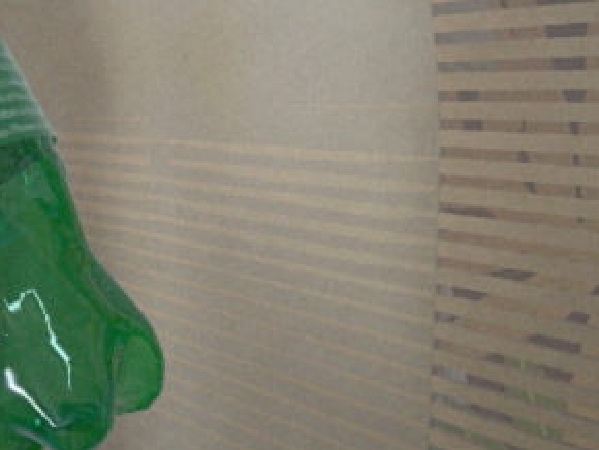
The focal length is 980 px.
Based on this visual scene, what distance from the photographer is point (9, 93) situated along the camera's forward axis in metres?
0.219

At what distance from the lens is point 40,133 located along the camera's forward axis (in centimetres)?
22.4

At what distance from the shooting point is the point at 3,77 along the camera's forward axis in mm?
220

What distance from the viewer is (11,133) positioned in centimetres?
21.4

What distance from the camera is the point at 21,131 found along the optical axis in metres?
0.217
